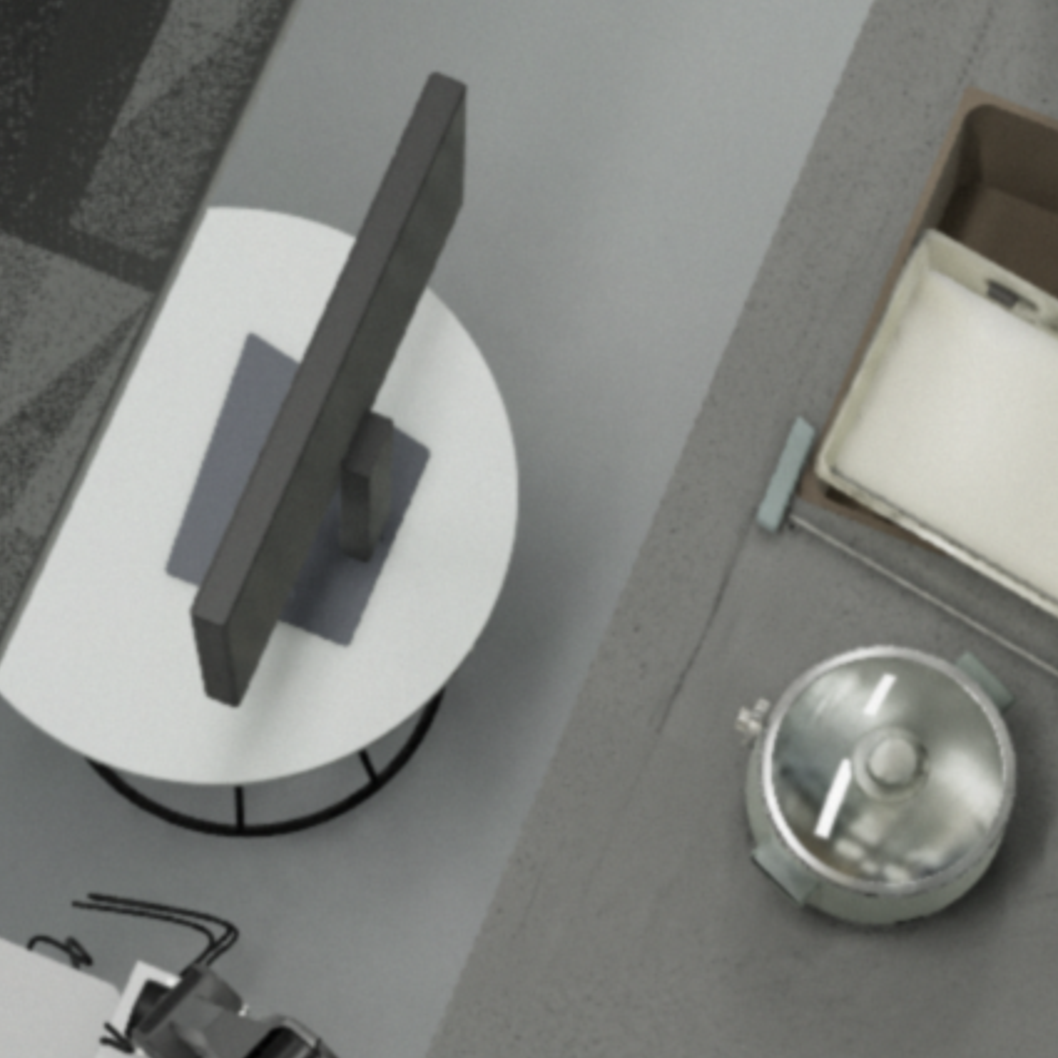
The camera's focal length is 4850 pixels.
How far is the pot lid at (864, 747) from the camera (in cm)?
444.7
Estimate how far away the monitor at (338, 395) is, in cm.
438.3
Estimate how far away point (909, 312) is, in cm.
472.3
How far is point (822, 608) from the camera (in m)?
4.650
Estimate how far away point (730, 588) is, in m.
4.657
